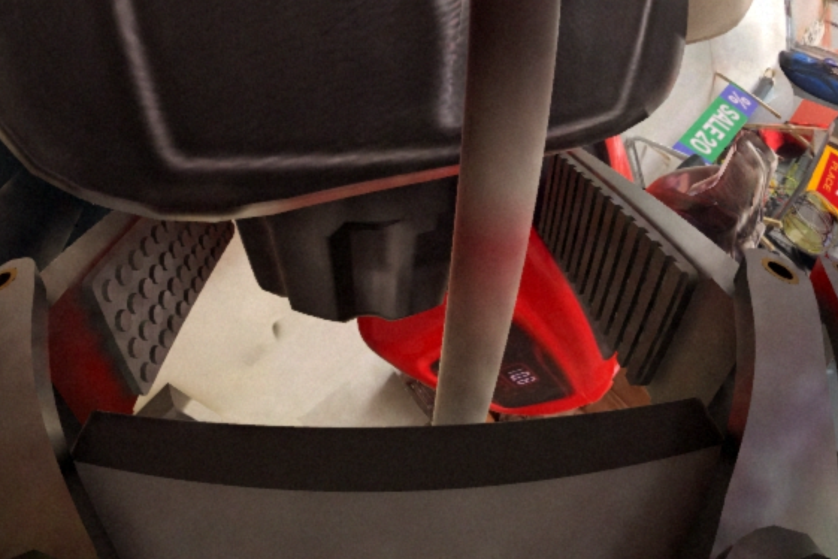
### State the distance between the gripper fingertips and the point at <430, 329>.
28.5 cm

### State the distance between the gripper fingertips and the point at <586, 369>.
43.0 cm

### State the distance between the gripper fingertips and the point at <520, 298>.
24.8 cm

